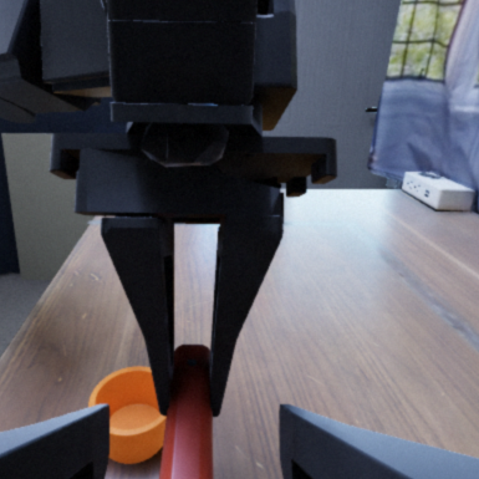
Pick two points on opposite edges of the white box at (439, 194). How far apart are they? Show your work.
Physical size ≈ 14.7 cm
Endpoints: (403, 180), (471, 206)
Size in pixels = √((471 - 403)² + (206 - 180)²) = 73 px
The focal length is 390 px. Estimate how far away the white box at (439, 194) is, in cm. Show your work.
Depth = focal length × physical size / size in pixels = 390 × 14.7 / 73 = 78.5 cm
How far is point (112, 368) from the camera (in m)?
0.348
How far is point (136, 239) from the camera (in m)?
0.129
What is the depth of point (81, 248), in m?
0.583
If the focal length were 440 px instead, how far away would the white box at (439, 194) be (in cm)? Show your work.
Depth = focal length × physical size / size in pixels = 440 × 14.7 / 73 = 88.6 cm
